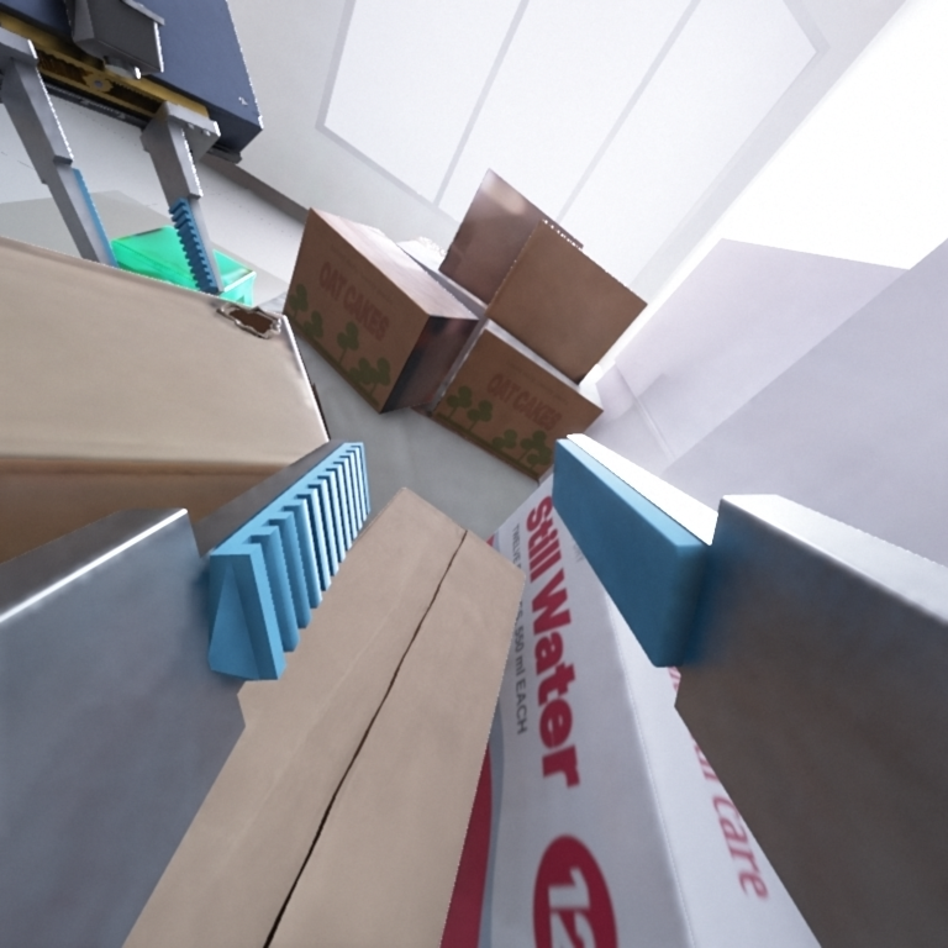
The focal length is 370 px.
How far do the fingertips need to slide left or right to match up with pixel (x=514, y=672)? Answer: Right: 3.8 cm.
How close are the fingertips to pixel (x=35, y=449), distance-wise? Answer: 11.1 cm.
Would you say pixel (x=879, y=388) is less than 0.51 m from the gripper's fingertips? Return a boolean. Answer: True
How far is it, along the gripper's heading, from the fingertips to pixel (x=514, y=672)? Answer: 12.7 cm.
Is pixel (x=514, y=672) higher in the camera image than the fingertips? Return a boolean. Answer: False.
